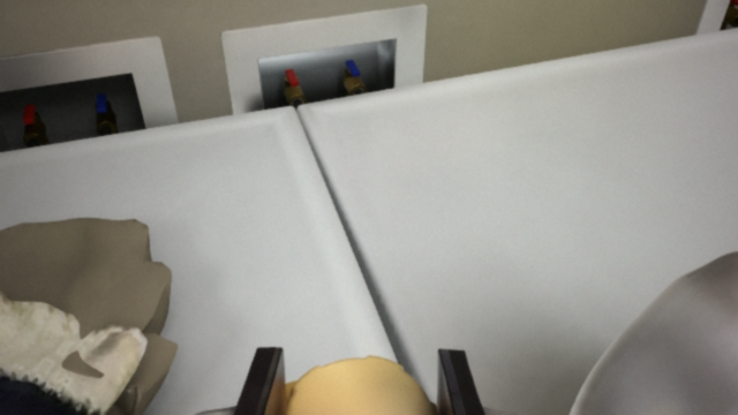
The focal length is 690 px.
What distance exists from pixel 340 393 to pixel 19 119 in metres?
0.914

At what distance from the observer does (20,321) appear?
17.31 inches

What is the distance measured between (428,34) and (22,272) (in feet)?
2.048

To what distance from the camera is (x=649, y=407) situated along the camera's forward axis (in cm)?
28.3

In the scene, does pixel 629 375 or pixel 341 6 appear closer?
pixel 629 375

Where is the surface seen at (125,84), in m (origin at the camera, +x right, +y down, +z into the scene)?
(-0.340, -0.171, 0.954)

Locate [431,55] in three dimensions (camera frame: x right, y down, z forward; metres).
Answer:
(0.089, -0.216, 0.975)

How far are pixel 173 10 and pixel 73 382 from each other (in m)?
0.534

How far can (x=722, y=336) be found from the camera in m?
0.263

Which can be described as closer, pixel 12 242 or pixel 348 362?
pixel 348 362

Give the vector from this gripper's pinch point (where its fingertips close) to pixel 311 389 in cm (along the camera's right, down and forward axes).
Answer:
(-1.2, 0.0, -1.3)

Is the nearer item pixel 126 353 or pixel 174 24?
pixel 126 353

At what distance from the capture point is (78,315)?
0.465 meters

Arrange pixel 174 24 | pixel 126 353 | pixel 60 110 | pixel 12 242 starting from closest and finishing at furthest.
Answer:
1. pixel 126 353
2. pixel 12 242
3. pixel 174 24
4. pixel 60 110

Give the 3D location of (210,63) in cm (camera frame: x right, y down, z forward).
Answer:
(-20.4, -18.5, 88.1)

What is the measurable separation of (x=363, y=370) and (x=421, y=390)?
0.052ft

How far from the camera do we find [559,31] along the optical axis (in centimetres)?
101.7

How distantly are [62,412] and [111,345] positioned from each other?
0.162 feet

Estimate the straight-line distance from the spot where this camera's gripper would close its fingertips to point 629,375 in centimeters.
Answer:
15.9

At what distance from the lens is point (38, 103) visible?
0.933m

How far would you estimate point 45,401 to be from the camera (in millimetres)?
403

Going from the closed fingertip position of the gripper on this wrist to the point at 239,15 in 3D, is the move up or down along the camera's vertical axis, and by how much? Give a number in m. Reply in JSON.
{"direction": "up", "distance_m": 0.286}

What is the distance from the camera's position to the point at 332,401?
0.567 feet

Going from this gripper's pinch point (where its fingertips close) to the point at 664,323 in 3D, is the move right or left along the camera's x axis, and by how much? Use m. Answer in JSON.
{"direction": "right", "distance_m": 0.126}

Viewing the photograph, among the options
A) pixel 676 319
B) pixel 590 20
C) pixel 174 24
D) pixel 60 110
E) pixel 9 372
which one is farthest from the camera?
pixel 590 20

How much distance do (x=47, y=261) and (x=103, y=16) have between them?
0.378 metres

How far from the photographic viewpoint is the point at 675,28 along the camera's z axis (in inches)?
42.56
